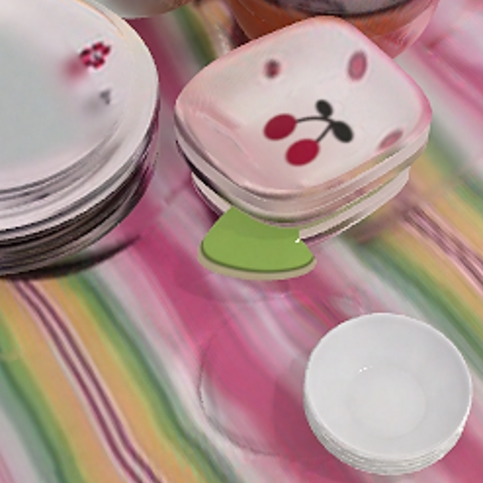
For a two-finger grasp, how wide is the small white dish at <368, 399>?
3.1 inches
